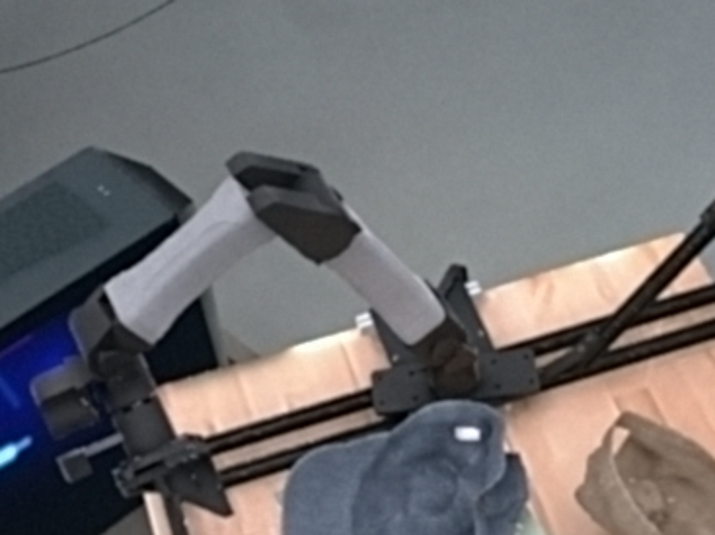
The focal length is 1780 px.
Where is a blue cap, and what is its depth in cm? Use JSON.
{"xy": [458, 462], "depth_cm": 189.8}
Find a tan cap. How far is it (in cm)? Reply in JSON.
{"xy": [710, 526], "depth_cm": 199.0}
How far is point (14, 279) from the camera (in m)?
2.65
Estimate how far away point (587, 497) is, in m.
1.94
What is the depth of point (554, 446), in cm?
209.5
